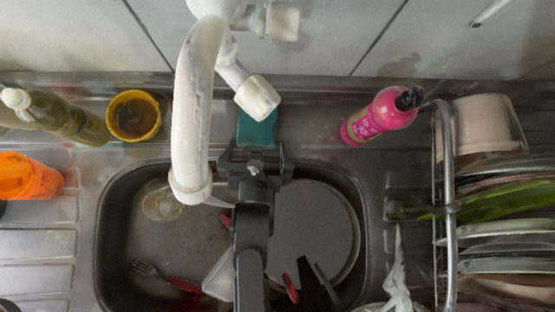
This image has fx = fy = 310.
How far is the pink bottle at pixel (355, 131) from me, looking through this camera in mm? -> 582 millimeters
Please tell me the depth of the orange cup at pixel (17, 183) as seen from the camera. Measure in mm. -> 584 millimeters
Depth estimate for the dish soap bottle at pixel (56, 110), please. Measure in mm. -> 461 millimeters
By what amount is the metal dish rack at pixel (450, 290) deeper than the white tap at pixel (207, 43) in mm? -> 291 millimeters
